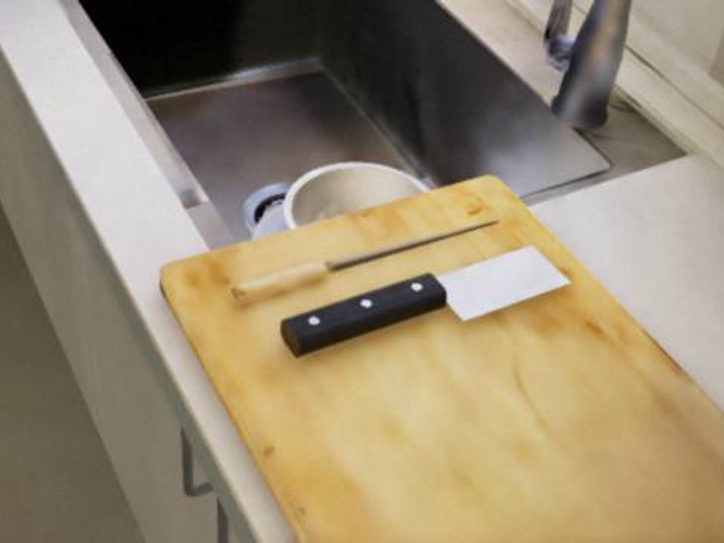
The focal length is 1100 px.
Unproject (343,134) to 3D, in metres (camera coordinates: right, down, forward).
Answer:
(-0.023, -0.166, 1.337)

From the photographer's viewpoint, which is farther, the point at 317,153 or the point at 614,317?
the point at 317,153

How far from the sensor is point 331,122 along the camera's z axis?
135.3 cm

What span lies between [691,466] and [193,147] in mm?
770

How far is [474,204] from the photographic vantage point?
0.875m

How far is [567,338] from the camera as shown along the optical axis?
77.4cm

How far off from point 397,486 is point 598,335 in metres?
0.201

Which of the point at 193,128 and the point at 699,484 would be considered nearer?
the point at 699,484

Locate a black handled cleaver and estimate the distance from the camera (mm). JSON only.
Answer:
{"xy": [480, 299], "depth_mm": 781}

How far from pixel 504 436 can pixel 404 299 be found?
12.0 centimetres

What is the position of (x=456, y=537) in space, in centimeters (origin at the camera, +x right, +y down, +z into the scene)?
(5.5, 15.6, 64.6)

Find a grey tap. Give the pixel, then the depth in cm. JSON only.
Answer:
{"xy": [601, 33], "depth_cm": 95.6}

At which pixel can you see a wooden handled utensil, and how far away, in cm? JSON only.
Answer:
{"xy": [281, 281], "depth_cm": 77.8}

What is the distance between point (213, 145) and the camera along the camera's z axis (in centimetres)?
130.0

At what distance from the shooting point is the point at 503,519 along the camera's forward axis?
658 millimetres

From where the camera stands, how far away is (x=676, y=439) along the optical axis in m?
0.715

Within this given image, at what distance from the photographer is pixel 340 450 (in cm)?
68.5

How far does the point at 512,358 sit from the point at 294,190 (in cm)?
38.2

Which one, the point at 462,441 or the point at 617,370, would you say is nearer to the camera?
the point at 462,441

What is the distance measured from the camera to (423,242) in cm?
83.3
